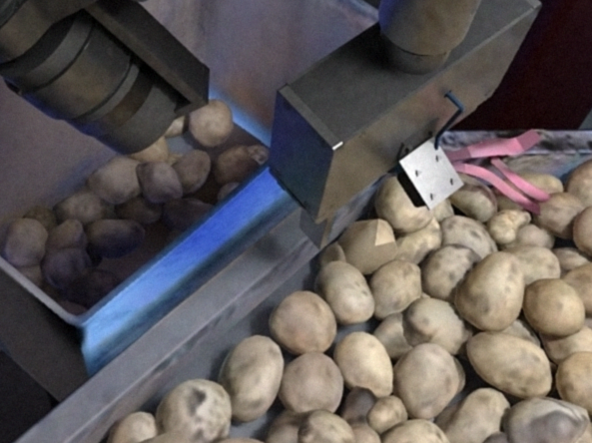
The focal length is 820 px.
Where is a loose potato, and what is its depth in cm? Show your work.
Position in the image: (488, 290)
Endpoints: (469, 322), (520, 265)
Apparent size = √((520 - 469)² + (322 - 265)²) = 76 px
True size ≈ 5.5 cm
Depth = focal length × true size / apparent size = 820 × 5.5 / 76 = 59.3 cm
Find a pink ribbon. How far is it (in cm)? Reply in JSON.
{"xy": [519, 143], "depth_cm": 68.5}
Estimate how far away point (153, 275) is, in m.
0.607
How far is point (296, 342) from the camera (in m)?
0.603
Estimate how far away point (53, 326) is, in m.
0.600
